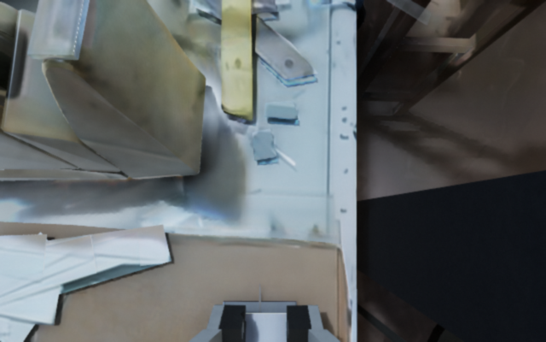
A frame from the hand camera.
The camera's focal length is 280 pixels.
Which sits further from the lens, the yellow strip at (x=240, y=42) or point (x=38, y=50)? The yellow strip at (x=240, y=42).
How far from point (x=161, y=287) is the grey pointed strip at (x=287, y=58)? 15.4 centimeters.
If I'm looking through this camera, how far away is the grey pointed strip at (x=287, y=58)? 17.6 centimeters.
Quick one: depth of point (x=161, y=287)? 15.6 centimeters.
